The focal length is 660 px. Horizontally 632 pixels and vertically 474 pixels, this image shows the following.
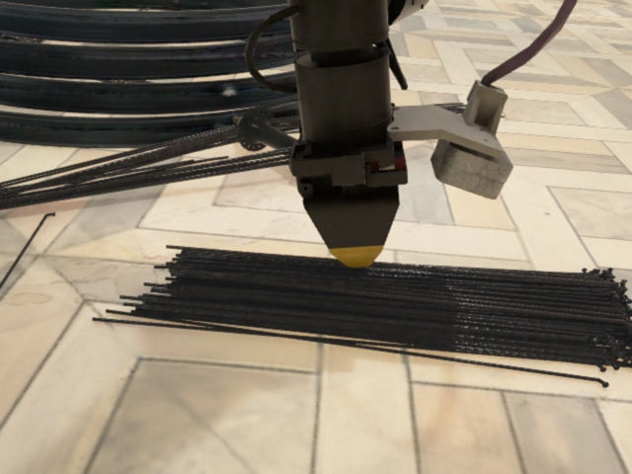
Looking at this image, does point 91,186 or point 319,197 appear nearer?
point 319,197

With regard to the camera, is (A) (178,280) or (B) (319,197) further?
(A) (178,280)

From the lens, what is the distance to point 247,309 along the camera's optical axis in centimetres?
44.5

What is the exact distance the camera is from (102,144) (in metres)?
0.71

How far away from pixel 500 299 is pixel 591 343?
0.06 m

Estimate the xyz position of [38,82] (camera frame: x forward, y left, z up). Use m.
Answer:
(0.697, 0.293, 0.163)

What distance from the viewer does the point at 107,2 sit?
3.995ft

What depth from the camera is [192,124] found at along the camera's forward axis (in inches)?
29.08

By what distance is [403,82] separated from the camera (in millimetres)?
422

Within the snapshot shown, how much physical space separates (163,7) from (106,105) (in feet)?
2.01

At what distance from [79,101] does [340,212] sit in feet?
1.38

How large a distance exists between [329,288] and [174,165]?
240 millimetres

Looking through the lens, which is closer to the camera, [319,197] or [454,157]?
[454,157]

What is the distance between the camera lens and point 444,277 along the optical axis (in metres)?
0.48

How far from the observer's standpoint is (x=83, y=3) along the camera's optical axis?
1.20 metres

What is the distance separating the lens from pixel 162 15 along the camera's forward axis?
734 mm

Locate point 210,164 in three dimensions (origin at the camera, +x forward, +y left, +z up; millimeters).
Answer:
(631, 100, 69)

